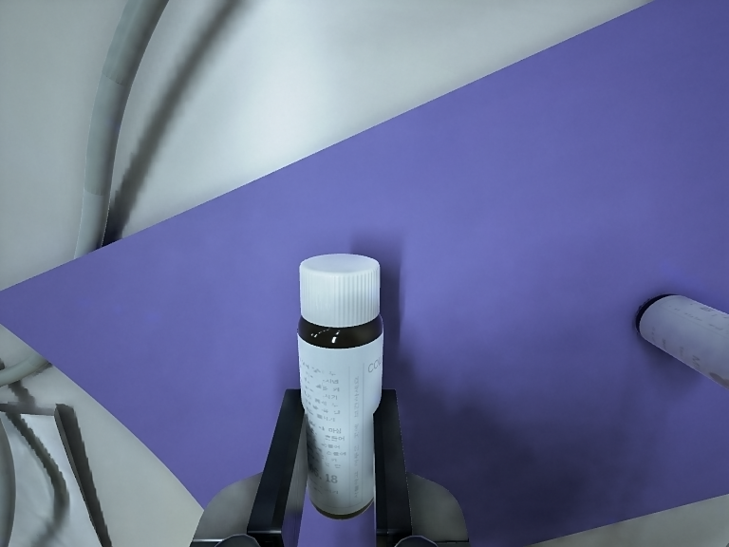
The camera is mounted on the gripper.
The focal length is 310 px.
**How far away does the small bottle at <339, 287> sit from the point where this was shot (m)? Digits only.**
0.07

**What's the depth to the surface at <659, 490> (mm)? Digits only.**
178

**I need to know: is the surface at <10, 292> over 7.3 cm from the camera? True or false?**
True.

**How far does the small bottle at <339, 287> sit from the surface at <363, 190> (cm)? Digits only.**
6

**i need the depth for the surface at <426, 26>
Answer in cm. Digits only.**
11

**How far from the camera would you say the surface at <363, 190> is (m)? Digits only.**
0.12

